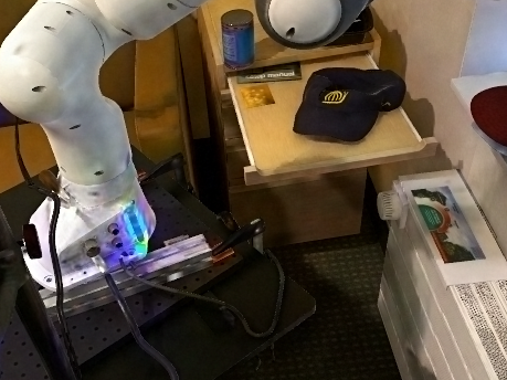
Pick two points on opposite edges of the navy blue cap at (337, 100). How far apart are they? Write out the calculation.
Actual size ~ 19.5 cm
Opposite edges: (302, 95), (393, 109)
Size in pixels = sqrt((393 - 302)**2 + (109 - 95)**2) = 92 px
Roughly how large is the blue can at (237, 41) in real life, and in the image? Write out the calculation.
Actual size ~ 13.4 cm
Opposite edges: (236, 9), (239, 69)
Size in pixels = sqrt((239 - 236)**2 + (69 - 9)**2) = 60 px
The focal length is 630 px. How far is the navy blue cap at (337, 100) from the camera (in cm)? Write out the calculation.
Depth = focal length * actual size / size in pixels = 630 * 19.5 / 92 = 133.5 cm
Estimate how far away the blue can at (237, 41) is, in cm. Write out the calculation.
Depth = focal length * actual size / size in pixels = 630 * 13.4 / 60 = 140.7 cm
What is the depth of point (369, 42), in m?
1.506
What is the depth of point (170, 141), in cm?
144.0
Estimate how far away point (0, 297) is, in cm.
59.4
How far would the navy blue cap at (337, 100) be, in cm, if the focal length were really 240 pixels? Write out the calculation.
Depth = focal length * actual size / size in pixels = 240 * 19.5 / 92 = 50.9 cm
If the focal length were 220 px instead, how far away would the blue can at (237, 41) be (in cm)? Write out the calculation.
Depth = focal length * actual size / size in pixels = 220 * 13.4 / 60 = 49.1 cm
